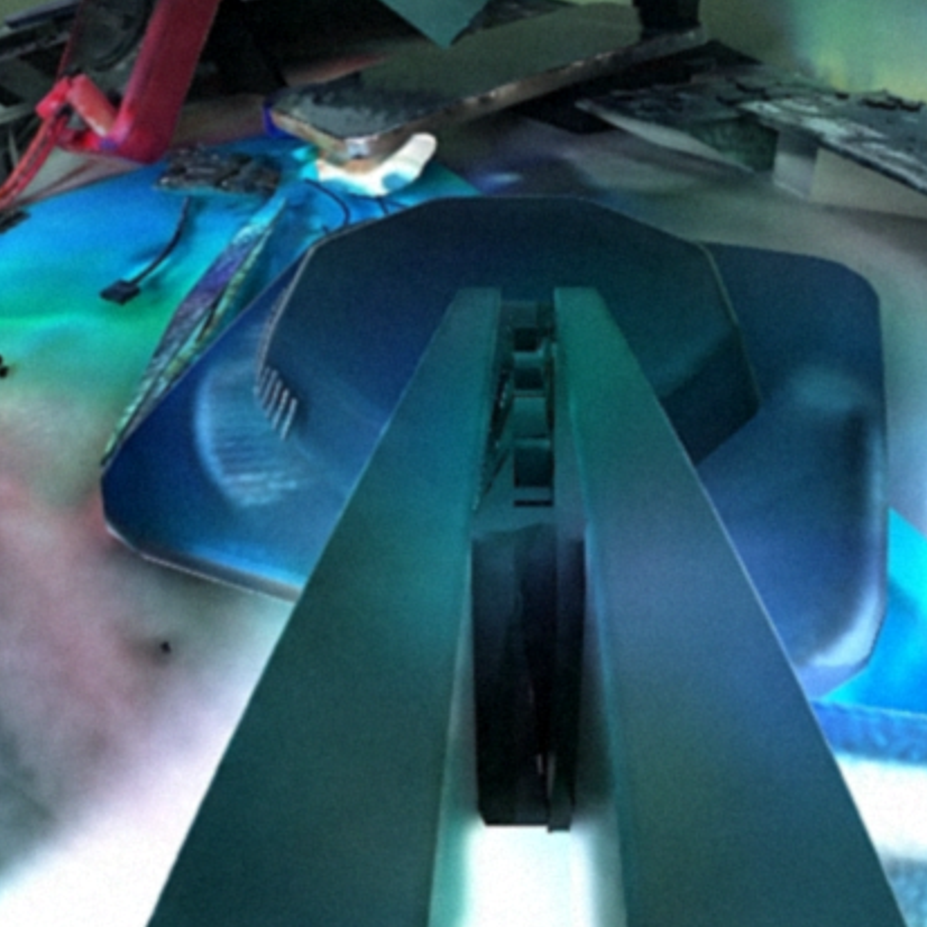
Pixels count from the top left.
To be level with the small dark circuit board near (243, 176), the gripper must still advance 185 mm.
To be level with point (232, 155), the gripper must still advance 200 mm.
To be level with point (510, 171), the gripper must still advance 200 mm.
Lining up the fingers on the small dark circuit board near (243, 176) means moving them 97 mm left and 6 mm up.
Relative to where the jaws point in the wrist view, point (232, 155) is 12 mm up.
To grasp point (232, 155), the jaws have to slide left.
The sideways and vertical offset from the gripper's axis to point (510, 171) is 6 mm left and 2 mm up.
